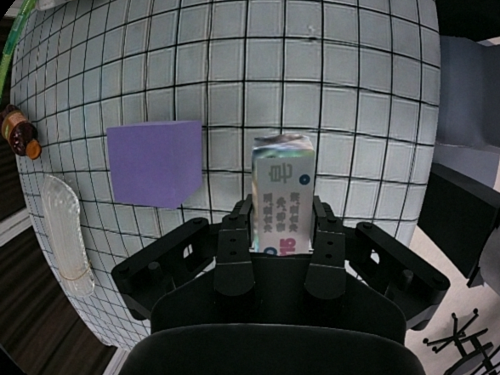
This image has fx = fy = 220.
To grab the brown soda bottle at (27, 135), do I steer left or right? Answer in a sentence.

To grasp the brown soda bottle at (27, 135), the jaws have to slide left.

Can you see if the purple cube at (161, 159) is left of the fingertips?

Yes.

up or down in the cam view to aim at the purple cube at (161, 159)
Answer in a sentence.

In my own camera frame, to point at the purple cube at (161, 159) I have to go up.

